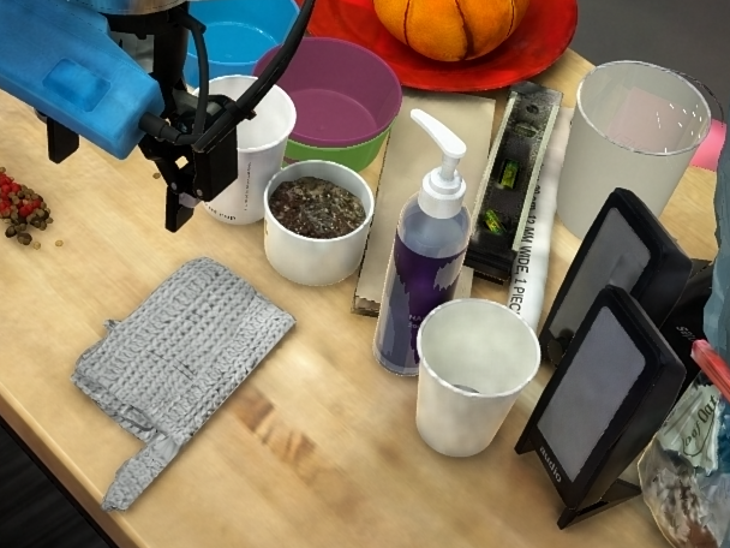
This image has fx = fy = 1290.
Prompt: Depth to the large cup located at (x=646, y=144), please.
1. 53.5cm
2. 101.4cm
Response: 2. 101.4cm

Prompt: Depth to pixel (x=21, y=499), please.
1. 69.8cm
2. 311.4cm
3. 114.9cm
4. 189.2cm
Response: 4. 189.2cm

Prompt: Depth to the black framed panel located at (x=630, y=358), please.
1. 74.2cm
2. 38.2cm
Response: 1. 74.2cm

Prompt: Depth to the small white bowl located at (x=312, y=264), please.
1. 92.6cm
2. 44.6cm
Response: 1. 92.6cm

Prompt: Depth to the spirit level located at (x=492, y=208), please.
1. 99.1cm
2. 53.4cm
Response: 1. 99.1cm

Prompt: Depth to the white paper cup located at (x=486, y=357), please.
1. 87.4cm
2. 128.7cm
3. 189.5cm
Response: 1. 87.4cm

Prompt: Please report the distance between the lens and pixel (x=526, y=494).
1. 85.6cm
2. 56.0cm
Response: 1. 85.6cm

